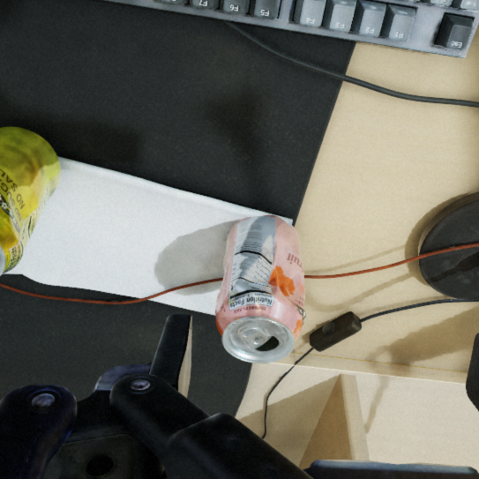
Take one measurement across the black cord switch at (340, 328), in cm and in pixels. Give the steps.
Real size ≈ 6.0 cm
Edges: (310, 345), (359, 318)
Size in the image = sqrt((359 - 310)^2 + (345 - 318)^2) = 56 px
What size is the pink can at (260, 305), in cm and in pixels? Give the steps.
Real size ≈ 12.1 cm
Edges: (260, 216), (260, 363)
Size in the image = 363 - 216 = 147 px
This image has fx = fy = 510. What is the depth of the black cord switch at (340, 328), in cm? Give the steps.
Depth = focal length * real size / size in the image = 510 * 6.0 / 56 = 54.6 cm
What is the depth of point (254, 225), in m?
0.427
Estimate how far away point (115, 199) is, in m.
0.441
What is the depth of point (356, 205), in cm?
45.1
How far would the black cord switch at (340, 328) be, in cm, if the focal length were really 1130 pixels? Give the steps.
Depth = focal length * real size / size in the image = 1130 * 6.0 / 56 = 121.1 cm
